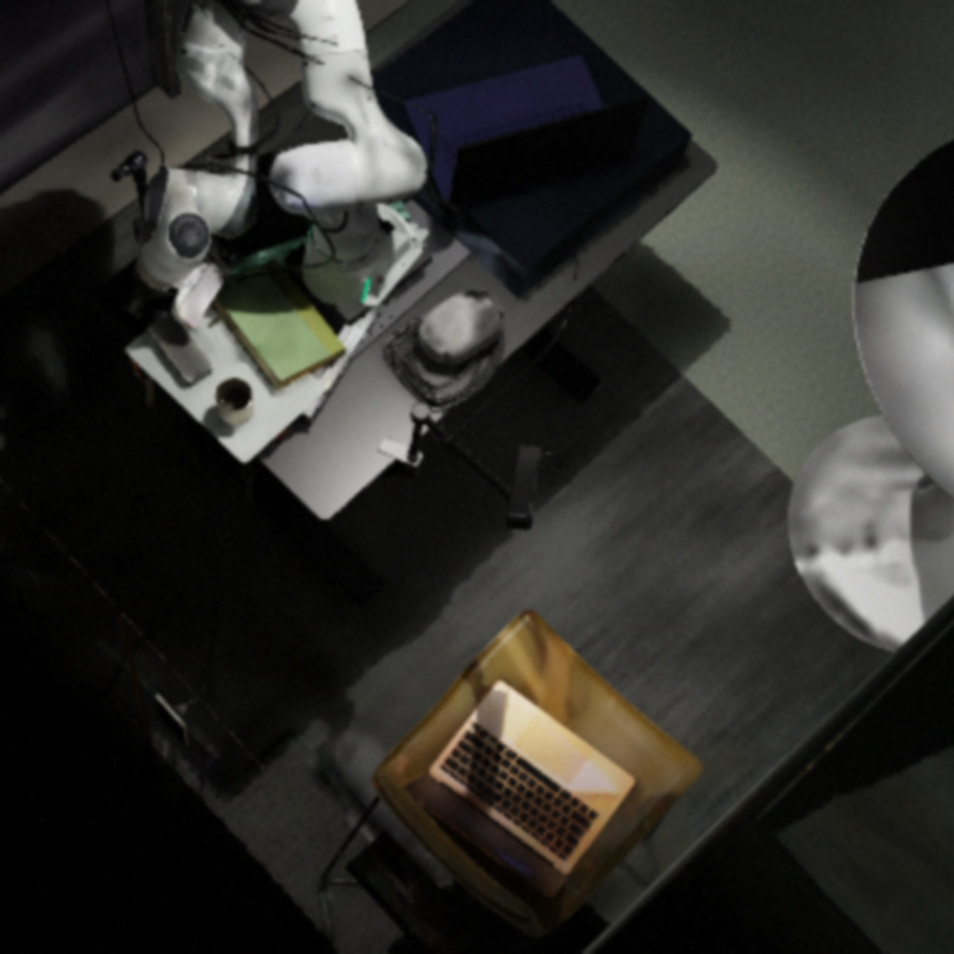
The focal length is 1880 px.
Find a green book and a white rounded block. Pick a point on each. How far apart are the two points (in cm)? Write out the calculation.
Green book: at (286, 341), depth: about 326.8 cm
White rounded block: at (475, 329), depth: about 331.9 cm
Gap across the image: about 32.8 cm
Depth gap = 331.9 - 326.8 = 5.1 cm
Distance = sqrt(gap across the image^2 + depth gap^2) = sqrt(32.8^2 + 5.1^2) = 33.2 cm
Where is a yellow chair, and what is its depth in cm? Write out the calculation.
Pixel: (560, 679)
Opposite edges: (410, 730), (591, 894)
Apparent size = sqrt((591 - 410)^2 + (894 - 730)^2) = 244 px
Actual size: about 42.6 cm
Distance = focal length * actual size / apparent size = 1880 * 42.6 / 244 = 328.2 cm
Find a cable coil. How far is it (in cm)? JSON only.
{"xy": [495, 346], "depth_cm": 340.4}
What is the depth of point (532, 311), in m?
3.456
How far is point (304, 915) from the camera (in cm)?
390.9
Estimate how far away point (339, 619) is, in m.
4.159
